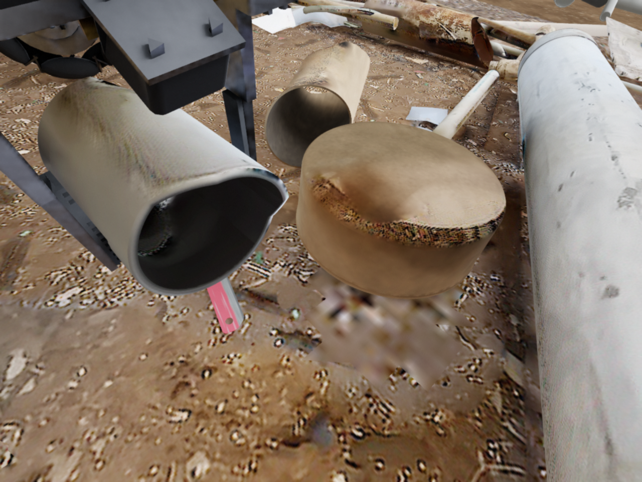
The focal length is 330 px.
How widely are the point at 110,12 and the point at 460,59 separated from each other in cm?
80.7

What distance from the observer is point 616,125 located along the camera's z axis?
29.9 cm

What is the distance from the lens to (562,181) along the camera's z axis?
0.281 m

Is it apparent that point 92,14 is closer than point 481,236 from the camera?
Yes

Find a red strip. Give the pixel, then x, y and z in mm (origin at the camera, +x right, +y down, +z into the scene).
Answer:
(232, 309), at (-69, 53, 258)

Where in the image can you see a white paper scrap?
(437, 114)

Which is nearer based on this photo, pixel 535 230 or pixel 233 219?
pixel 233 219

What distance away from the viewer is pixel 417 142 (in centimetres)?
32.0

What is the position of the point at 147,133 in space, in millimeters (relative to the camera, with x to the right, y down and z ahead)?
(-77, -48, 149)

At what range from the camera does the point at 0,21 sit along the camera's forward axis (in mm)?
74

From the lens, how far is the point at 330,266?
0.288 m

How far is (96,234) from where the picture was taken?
14.5 cm

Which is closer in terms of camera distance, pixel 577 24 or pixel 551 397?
pixel 551 397

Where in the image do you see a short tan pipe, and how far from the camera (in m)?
(292,111), 0.447 m

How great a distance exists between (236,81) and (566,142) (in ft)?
1.029

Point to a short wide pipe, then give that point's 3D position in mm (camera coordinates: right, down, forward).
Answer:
(178, 213), at (-95, -18, 223)

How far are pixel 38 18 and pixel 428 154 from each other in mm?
282

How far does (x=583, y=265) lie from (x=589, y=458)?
11.3 centimetres

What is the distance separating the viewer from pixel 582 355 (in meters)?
0.178

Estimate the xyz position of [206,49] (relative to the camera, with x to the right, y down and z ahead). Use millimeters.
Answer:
(-27, -46, 80)

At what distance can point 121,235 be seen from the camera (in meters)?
0.137
